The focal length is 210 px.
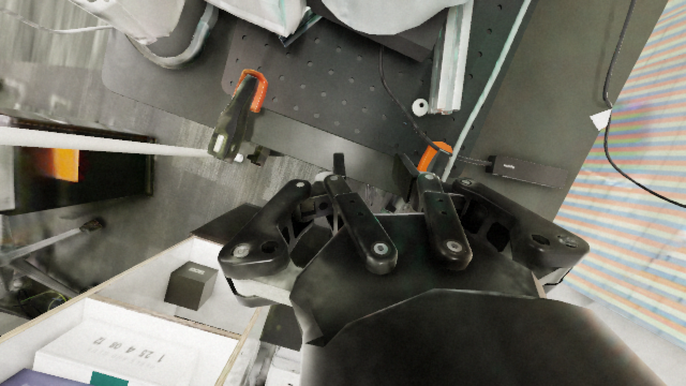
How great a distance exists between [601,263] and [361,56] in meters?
0.88

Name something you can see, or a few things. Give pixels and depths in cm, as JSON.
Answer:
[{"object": "grey ring", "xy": [178, 61], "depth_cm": 24.0}, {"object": "white box", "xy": [129, 353], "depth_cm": 36.6}, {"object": "small black box", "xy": [208, 272], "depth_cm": 67.3}, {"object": "dark grey hub", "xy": [539, 172], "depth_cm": 26.0}]

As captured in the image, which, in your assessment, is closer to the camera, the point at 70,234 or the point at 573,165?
the point at 573,165

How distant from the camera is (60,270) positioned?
47.59 inches

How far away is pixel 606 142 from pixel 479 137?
227mm

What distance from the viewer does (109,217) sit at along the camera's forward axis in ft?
3.84

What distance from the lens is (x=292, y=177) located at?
116.0cm

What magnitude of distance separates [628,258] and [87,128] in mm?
1831

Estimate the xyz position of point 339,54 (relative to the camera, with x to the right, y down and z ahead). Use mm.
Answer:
(-4, -157, 240)

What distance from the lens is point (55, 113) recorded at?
108.2 centimetres

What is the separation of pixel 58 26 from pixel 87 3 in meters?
1.74

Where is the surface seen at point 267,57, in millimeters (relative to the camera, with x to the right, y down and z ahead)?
(-85, -153, 239)

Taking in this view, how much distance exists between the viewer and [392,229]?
0.09 metres

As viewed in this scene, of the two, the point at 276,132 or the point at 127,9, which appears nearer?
the point at 127,9

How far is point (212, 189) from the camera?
3.804 ft

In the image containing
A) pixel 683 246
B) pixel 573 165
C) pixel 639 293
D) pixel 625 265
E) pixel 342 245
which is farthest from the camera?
pixel 625 265

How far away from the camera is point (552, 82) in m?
0.26

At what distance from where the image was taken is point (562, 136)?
0.27m
